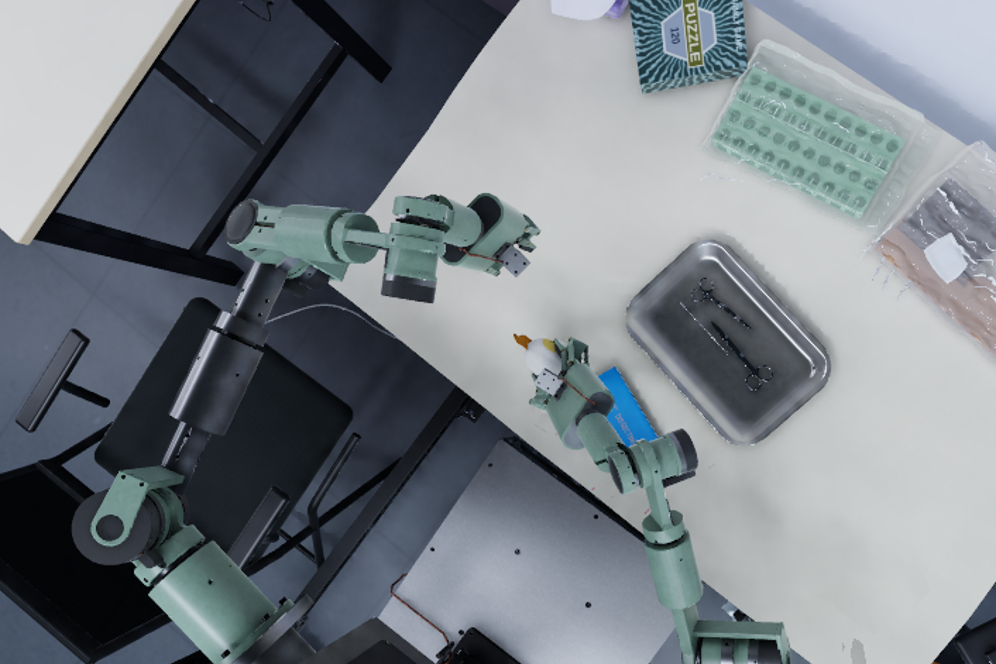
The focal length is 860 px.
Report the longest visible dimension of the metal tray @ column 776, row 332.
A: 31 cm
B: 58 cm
A
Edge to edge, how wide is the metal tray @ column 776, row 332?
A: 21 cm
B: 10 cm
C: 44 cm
A
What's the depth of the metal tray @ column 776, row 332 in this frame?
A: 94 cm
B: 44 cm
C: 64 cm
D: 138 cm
D
